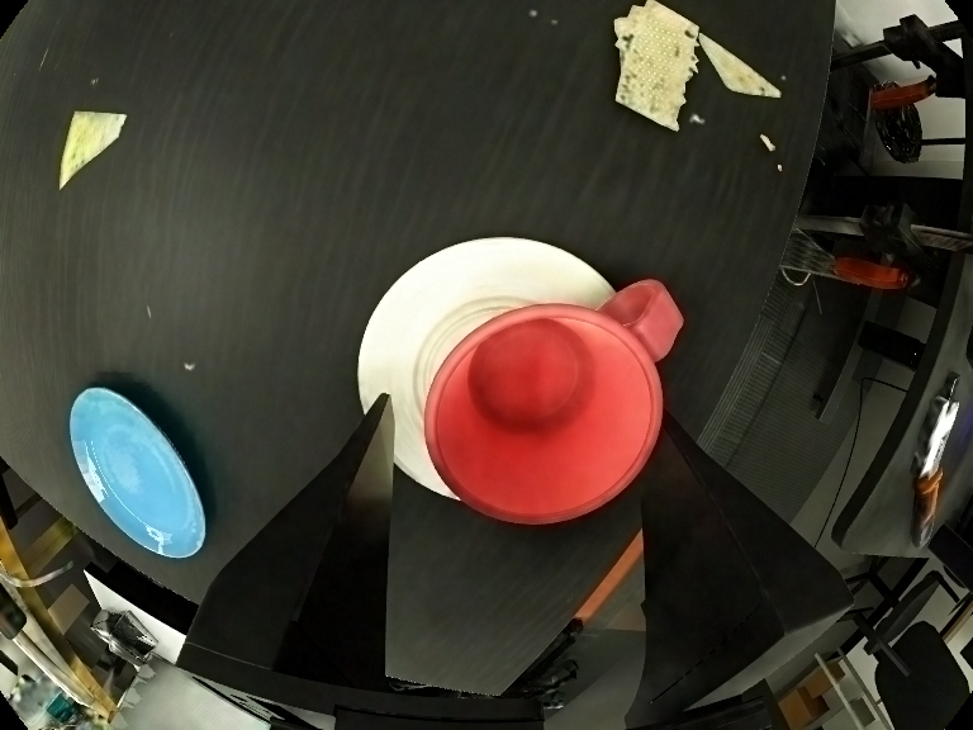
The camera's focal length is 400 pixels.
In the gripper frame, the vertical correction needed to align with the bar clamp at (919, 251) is 2.4 inches up.
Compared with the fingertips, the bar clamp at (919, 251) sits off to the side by 10.9 inches right.
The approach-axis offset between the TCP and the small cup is 0.6 inches.
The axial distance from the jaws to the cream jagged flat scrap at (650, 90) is 1.6 inches.
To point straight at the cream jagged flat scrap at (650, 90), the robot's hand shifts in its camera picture up.
